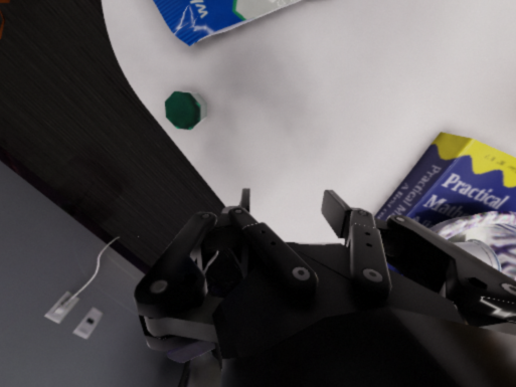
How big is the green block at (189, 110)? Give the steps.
Real size ~ 4.5 cm
Edges: (165, 110), (207, 110)
Apparent size = 207 - 165 = 42 px
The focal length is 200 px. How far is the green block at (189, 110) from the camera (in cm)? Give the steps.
Depth = focal length * real size / apparent size = 200 * 4.5 / 42 = 21.4 cm
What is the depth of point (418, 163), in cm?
26.8
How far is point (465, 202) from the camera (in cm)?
24.7
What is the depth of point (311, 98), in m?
0.24
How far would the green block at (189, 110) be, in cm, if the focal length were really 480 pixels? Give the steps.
Depth = focal length * real size / apparent size = 480 * 4.5 / 42 = 51.4 cm
